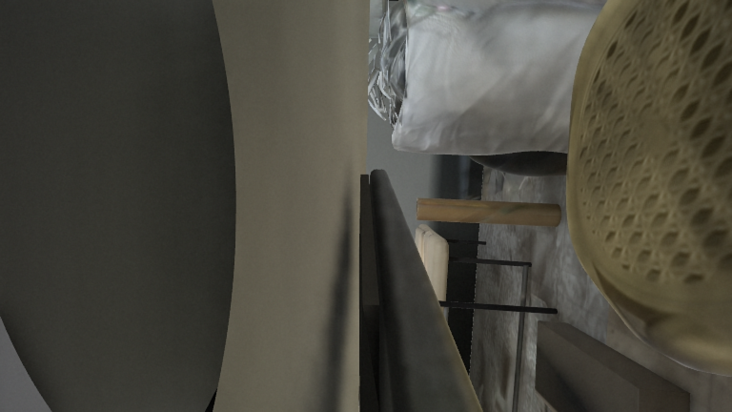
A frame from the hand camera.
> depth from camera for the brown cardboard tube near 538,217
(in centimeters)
132.6 centimeters.
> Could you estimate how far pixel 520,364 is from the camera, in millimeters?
1569 millimeters.
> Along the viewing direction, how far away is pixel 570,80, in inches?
26.2 inches.
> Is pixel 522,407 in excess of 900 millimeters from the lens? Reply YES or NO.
YES.
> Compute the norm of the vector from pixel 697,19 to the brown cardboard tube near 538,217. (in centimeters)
118.0 centimeters.
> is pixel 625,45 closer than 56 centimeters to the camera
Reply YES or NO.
YES.
